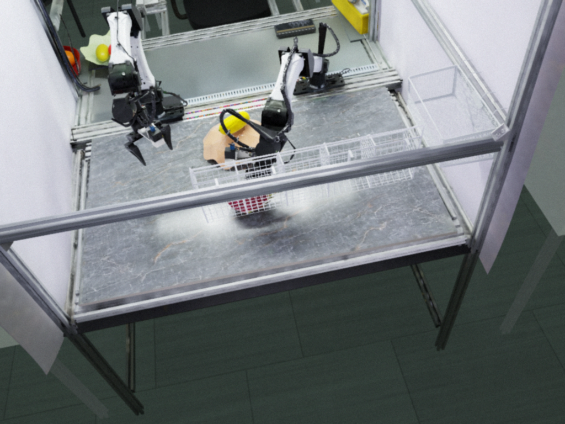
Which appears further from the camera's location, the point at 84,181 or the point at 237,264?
the point at 84,181

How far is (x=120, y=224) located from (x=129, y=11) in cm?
64.4

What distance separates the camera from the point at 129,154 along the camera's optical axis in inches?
72.40

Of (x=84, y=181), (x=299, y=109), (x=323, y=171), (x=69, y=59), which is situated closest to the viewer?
(x=323, y=171)

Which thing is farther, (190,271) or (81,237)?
(81,237)

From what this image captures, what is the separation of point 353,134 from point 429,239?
488mm

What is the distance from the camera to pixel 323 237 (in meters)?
1.545

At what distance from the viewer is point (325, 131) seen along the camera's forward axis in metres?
1.833

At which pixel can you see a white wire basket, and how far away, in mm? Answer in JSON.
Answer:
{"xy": [475, 95], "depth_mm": 1323}

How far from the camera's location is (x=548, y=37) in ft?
3.342

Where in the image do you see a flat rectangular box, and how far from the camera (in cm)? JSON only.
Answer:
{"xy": [299, 28], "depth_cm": 222.1}

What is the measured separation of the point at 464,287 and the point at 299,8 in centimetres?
144.1

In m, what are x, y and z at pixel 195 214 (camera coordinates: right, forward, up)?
(-0.274, 1.640, -0.008)

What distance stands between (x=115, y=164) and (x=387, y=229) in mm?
952

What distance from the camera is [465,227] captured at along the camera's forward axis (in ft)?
5.142

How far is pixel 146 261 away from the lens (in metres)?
1.540

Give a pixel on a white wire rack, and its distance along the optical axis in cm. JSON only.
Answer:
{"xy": [193, 176], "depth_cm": 127.8}

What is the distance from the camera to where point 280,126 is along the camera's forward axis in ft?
4.801

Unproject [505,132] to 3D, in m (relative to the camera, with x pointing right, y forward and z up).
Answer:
(0.510, 1.196, 0.182)

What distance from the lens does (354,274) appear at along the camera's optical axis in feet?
5.073
